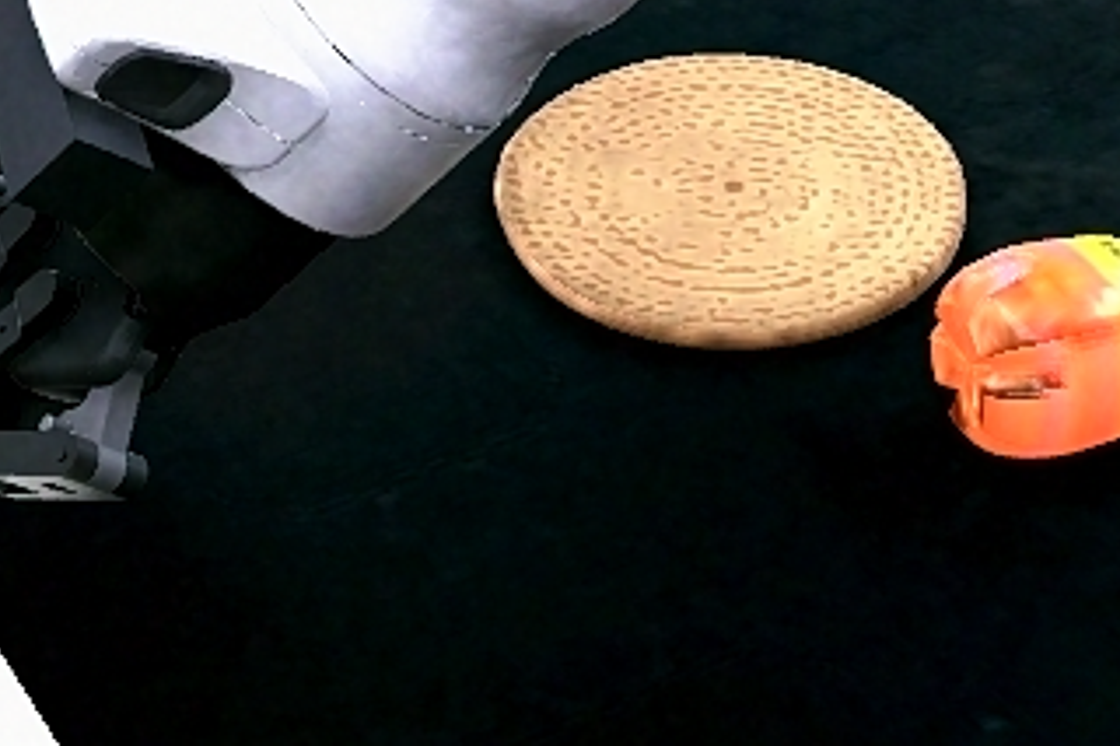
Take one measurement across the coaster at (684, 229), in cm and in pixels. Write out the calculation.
Actual size ≈ 15.5 cm
Edge pixels: (497, 203), (965, 203)
Size in the image = 965 - 497 = 468 px
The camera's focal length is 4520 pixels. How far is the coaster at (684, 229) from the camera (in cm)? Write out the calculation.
Distance from the camera = focal length * actual size / size in the image = 4520 * 15.5 / 468 = 149.7 cm
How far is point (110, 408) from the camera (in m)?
1.170
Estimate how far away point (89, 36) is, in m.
1.092
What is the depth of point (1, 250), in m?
1.199
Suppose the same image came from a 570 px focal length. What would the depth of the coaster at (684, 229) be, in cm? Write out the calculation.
Distance from the camera = focal length * actual size / size in the image = 570 * 15.5 / 468 = 18.9 cm
